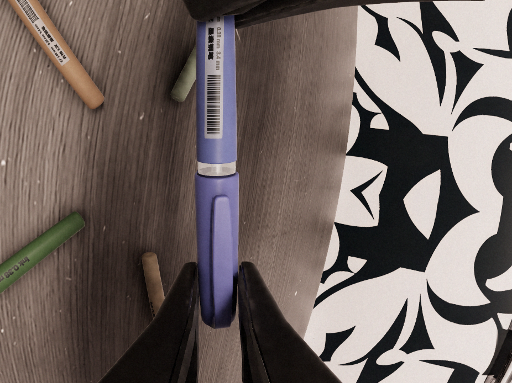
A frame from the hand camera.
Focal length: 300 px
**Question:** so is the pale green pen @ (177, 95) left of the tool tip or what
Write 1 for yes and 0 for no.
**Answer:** 1

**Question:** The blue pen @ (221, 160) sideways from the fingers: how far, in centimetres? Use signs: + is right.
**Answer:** 0.1

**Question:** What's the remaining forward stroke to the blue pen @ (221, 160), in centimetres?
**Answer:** 0.5

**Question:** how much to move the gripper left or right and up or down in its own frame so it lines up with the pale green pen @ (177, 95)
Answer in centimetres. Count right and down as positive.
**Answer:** (-2.6, -2.8)

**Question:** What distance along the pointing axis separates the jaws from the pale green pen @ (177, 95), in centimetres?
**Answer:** 11.0

